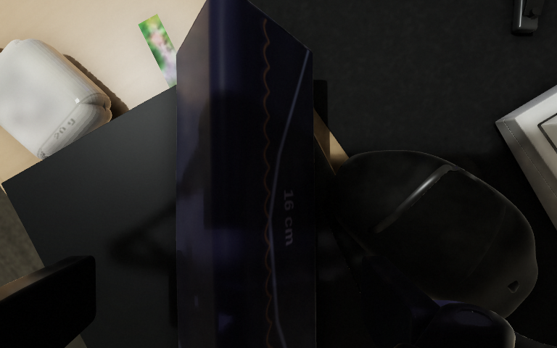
what in-plane offset gets the end effector aligned with the spot at pixel (178, 102) in the wrist cam view
Give it in millimeters.

Left: 31mm, up: 66mm.

what in-plane offset gets the end effector aligned with the spot at pixel (277, 114) in the wrist cam view
Give it in millimeters.

Right: 15mm, up: 58mm.

what in-plane offset gets the end effector aligned with the spot at pixel (151, 224) in the wrist cam view
Give it in millimeters.

Left: 48mm, up: 8mm.

How much does the wrist need to advance for the fingertips to be even with the spot at pixel (277, 114), in millimeters?

10mm.

How far ahead of your fingertips is the spot at pixel (178, 102), counting only the way the gripper faces, in millimeters?

34mm.

